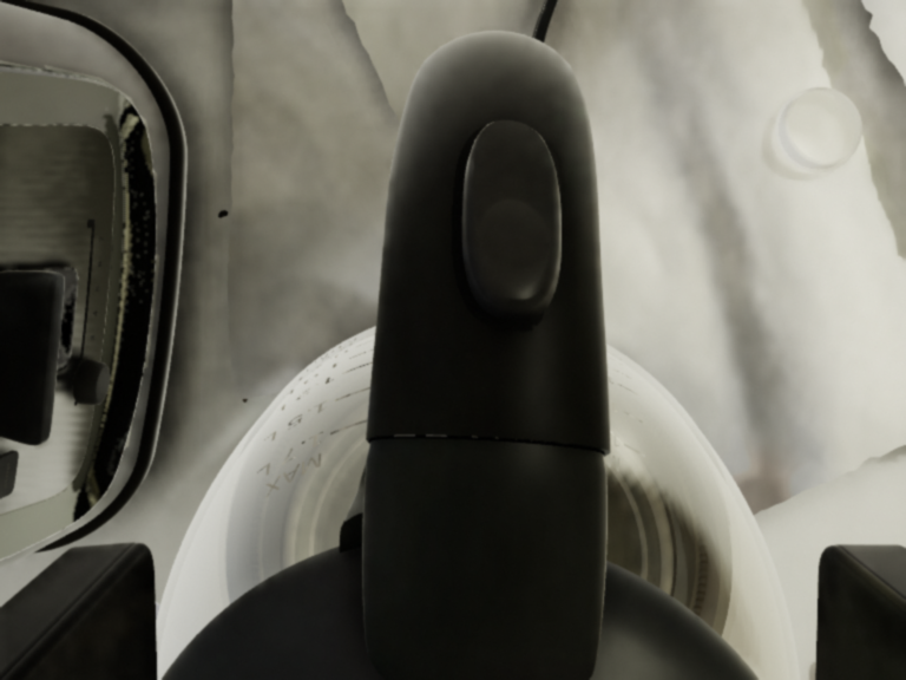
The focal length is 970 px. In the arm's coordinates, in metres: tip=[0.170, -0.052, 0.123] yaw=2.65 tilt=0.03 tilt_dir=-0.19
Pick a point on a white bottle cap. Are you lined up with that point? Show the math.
White bottle cap: at (805, 135)
Going straight down, the gripper lands at: (481, 536)
Error right in the image ≈ 0.099 m
Error up in the image ≈ 0.069 m
Image right, in the arm's axes = (cos(yaw), sin(yaw)) = (cos(2.65), sin(2.65)) = (-0.882, 0.472)
Image up, in the arm's axes = (-sin(yaw), cos(yaw)) = (-0.472, -0.882)
Move = error right × image right + error up × image up = 0.099 × (-0.882, 0.472) + 0.069 × (-0.472, -0.882) = (-0.120, -0.014) m
New position = tip + move = (0.170, -0.052) + (-0.120, -0.014) = (0.050, -0.066) m
Distance to move = √((-0.120)² + (-0.014)²) = 0.121 m
Lined up (within 0.02 m)? 0.121 ≥ 0.02, so no
